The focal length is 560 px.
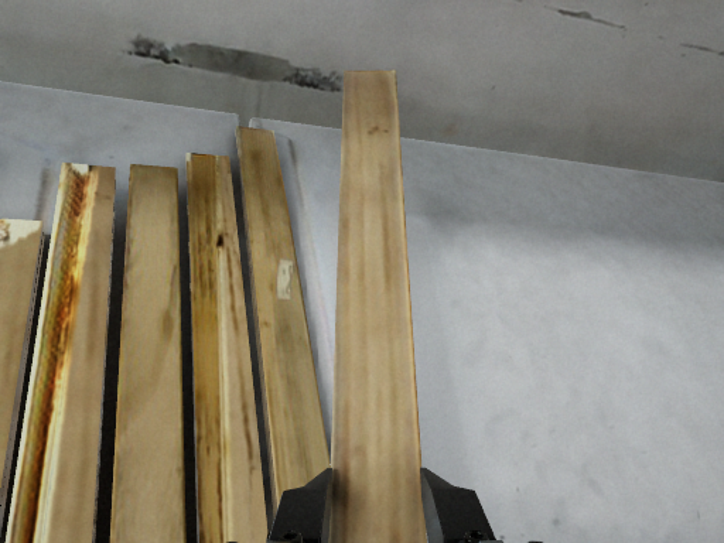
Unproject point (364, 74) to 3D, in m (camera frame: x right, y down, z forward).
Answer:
(0.001, -0.119, 0.338)

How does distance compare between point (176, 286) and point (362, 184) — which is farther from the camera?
point (176, 286)

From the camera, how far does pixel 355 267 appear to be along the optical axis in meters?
0.248

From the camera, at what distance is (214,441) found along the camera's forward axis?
0.944 ft

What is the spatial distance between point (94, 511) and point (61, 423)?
4.3cm

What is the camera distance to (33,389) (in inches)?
10.21

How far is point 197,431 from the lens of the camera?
288 mm

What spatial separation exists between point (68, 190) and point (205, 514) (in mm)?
208

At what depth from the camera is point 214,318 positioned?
1.097 feet

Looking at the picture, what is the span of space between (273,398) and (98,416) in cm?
9.0

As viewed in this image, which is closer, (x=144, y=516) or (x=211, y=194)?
(x=144, y=516)

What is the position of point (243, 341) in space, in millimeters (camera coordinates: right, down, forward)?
(-69, 41, 331)

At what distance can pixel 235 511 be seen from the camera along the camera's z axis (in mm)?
270

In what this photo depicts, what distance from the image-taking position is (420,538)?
0.592ft

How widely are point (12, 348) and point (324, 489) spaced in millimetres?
204

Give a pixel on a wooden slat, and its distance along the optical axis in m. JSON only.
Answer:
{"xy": [296, 378], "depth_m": 0.326}

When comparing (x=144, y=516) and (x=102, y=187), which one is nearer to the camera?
(x=144, y=516)

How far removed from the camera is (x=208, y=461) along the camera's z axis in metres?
0.281

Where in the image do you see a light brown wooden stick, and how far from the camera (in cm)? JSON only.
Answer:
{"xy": [366, 412], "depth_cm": 20.7}
